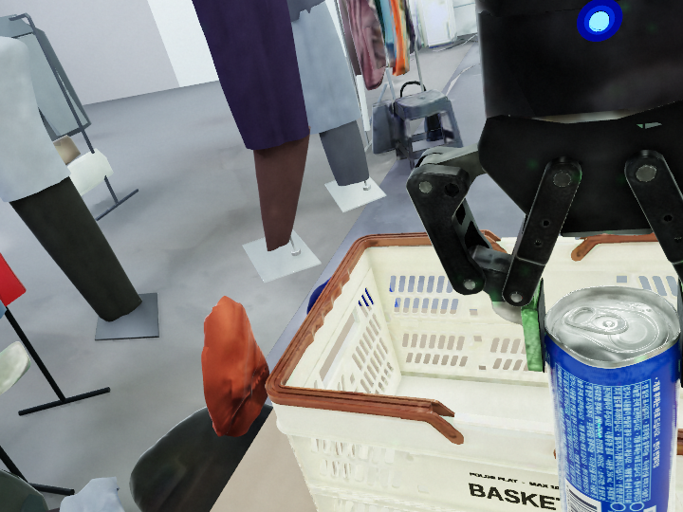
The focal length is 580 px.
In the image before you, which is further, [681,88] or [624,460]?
[624,460]

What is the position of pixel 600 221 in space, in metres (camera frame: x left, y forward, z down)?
(-0.093, 0.210, -0.012)

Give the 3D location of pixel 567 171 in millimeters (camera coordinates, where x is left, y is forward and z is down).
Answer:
(-76, 198, -29)

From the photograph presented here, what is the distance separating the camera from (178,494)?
55.27 inches

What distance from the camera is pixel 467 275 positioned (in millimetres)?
240

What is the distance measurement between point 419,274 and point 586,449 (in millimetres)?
395

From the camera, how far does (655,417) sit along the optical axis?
0.238 m

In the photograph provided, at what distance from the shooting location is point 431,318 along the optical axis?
67.2 cm

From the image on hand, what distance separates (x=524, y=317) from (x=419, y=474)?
26.1 centimetres

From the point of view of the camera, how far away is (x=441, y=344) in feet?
2.582

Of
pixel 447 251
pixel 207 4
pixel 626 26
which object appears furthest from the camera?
pixel 207 4

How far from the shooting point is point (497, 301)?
0.249 m

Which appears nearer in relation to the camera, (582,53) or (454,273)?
(582,53)

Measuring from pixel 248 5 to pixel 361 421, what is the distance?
1816 mm

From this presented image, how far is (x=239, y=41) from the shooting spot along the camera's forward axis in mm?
1976

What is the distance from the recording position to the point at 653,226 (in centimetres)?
19.9

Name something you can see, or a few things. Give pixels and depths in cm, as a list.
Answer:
- clothed mannequin [267,73]: 205.1 cm

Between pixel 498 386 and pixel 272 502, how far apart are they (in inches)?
11.49
